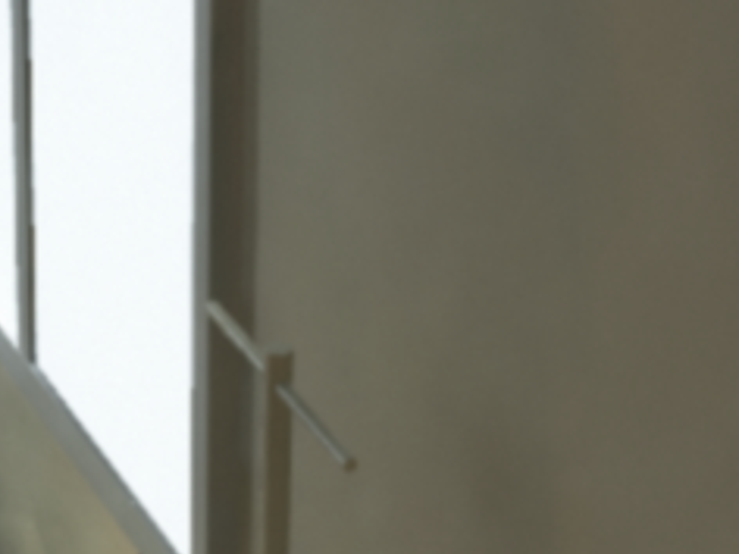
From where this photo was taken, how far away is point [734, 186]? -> 1.45 m
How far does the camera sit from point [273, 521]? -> 1.79 m
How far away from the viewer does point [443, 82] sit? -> 1.72 m
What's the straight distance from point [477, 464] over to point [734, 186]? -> 0.34 m
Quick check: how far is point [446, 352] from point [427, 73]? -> 0.15 m
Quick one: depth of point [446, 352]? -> 1.77 m
